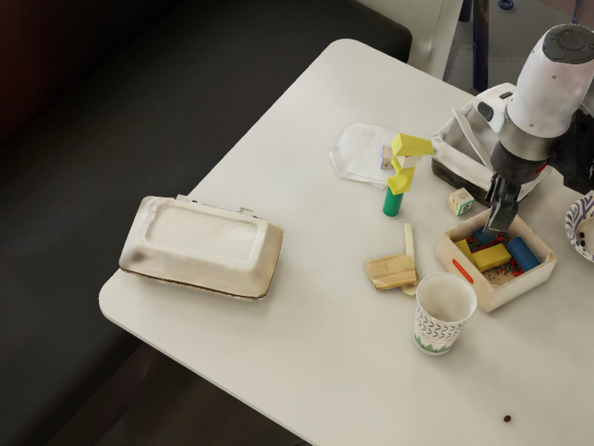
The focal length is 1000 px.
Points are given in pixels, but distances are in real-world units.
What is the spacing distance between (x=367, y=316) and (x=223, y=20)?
3.381 ft

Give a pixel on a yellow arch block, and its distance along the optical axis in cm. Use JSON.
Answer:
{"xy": [404, 183], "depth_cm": 160.4}

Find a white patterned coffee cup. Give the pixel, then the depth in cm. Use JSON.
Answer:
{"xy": [448, 310], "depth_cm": 151.3}

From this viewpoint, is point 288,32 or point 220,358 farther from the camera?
point 288,32

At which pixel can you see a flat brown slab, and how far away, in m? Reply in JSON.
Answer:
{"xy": [378, 273], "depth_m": 1.582}

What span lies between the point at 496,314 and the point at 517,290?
5.1 cm

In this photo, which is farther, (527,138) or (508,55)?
(508,55)

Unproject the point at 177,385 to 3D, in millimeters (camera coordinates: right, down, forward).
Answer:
(-271, 369, 2263)

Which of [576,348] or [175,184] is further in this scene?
[175,184]

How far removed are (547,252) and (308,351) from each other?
1.348 ft

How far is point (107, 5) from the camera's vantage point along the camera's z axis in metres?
2.128

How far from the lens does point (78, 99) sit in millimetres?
2131

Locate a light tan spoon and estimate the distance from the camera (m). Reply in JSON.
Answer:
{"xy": [410, 251], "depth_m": 1.614}

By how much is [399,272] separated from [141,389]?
863 mm

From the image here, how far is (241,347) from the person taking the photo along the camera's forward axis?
1.493m

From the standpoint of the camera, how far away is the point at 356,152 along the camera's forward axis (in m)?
1.743

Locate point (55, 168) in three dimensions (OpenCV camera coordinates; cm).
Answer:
(-48.7, -11.0, 201.2)

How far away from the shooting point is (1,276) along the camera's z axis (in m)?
1.848

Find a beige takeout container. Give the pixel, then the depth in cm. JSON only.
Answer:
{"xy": [237, 250], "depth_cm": 150.9}

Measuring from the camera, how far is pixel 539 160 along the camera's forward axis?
136.6 centimetres

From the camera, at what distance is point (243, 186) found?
1683 millimetres

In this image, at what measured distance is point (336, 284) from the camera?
61.98 inches
